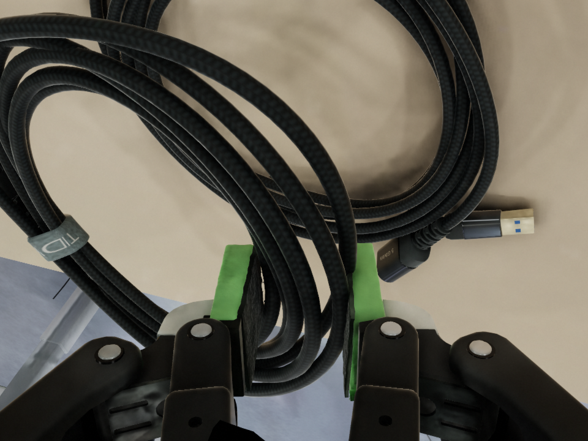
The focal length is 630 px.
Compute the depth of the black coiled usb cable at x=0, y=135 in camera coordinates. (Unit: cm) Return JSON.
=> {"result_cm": 20.0}
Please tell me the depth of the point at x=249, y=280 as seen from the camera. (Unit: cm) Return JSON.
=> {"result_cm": 15.8}
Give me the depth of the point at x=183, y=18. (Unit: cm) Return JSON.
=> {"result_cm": 24.0}
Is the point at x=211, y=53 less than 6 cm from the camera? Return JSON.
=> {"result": false}
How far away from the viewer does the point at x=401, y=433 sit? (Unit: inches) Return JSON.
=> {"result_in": 4.1}
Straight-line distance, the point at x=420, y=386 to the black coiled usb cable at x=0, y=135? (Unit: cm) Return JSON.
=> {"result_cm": 15.0}
